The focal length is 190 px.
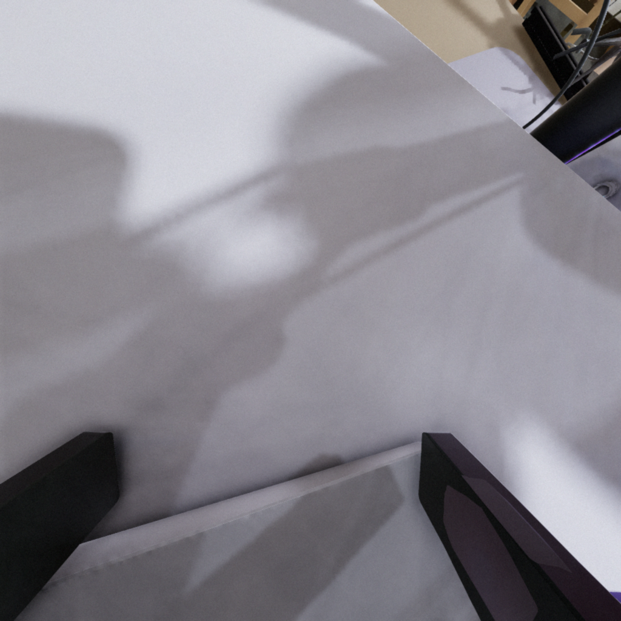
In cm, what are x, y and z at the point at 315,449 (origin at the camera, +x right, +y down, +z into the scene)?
(0.2, 4.7, 6.6)

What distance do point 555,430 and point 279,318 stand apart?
0.123 metres

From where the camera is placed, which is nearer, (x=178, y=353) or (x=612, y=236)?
(x=178, y=353)

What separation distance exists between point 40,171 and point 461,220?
169mm

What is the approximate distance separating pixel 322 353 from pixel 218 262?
0.169 feet

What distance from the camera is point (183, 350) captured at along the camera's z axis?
0.214ft

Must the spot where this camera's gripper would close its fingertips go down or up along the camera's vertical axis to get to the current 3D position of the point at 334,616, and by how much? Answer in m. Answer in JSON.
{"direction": "down", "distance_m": 0.038}

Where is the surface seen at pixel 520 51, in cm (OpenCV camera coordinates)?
(47.6, -58.8, 43.9)

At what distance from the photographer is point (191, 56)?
8.6 cm

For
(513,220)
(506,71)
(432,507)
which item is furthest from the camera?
(506,71)

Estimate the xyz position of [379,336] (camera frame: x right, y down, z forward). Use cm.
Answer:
(2.7, 1.0, 7.6)

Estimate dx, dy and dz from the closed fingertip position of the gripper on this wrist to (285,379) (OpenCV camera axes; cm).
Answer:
(0.3, -1.9, 0.0)

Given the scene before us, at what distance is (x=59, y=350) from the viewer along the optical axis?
0.198 ft

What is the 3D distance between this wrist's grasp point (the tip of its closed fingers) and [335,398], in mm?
24

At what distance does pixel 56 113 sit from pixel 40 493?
0.124 metres

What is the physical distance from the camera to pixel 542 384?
83 millimetres

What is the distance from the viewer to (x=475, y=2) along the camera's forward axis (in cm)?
44.5

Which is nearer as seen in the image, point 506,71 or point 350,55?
point 350,55

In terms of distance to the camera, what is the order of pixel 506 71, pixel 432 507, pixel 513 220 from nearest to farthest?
1. pixel 432 507
2. pixel 513 220
3. pixel 506 71

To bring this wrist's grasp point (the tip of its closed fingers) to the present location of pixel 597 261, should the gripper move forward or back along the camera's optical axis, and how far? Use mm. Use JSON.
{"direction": "forward", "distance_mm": 33}

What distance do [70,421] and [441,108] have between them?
0.672ft

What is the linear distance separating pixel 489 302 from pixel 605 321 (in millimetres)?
65

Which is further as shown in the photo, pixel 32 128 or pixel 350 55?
pixel 350 55

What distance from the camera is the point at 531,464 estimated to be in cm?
7.6

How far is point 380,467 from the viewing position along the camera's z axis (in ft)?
0.198

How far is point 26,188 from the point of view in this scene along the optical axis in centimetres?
6.7

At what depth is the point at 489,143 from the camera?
104mm
